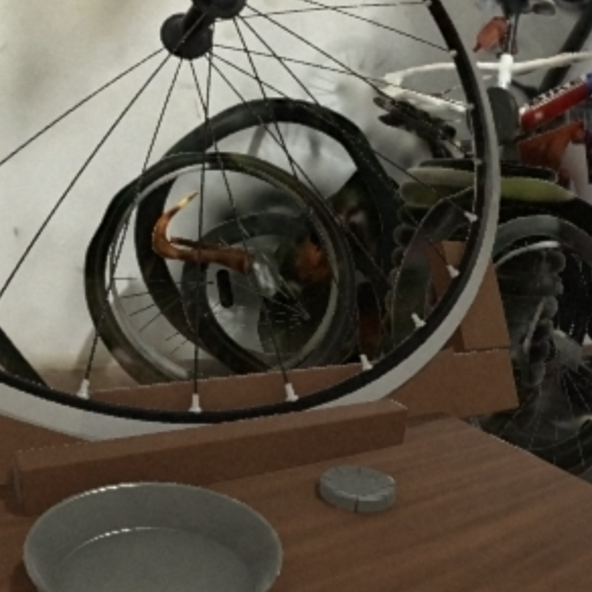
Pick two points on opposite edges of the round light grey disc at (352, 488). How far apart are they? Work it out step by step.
Physical span ≈ 4.0 cm
Edges: (320, 488), (394, 488)
Span in the image = 394 − 320 = 74 px
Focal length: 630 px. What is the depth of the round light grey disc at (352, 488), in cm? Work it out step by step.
Depth = focal length × physical span ÷ span in the image = 630 × 4.0 ÷ 74 = 34.1 cm
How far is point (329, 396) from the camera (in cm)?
40.0
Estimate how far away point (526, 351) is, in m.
1.21
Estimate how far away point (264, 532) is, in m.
0.25
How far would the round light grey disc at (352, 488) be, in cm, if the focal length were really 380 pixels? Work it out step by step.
Depth = focal length × physical span ÷ span in the image = 380 × 4.0 ÷ 74 = 20.5 cm
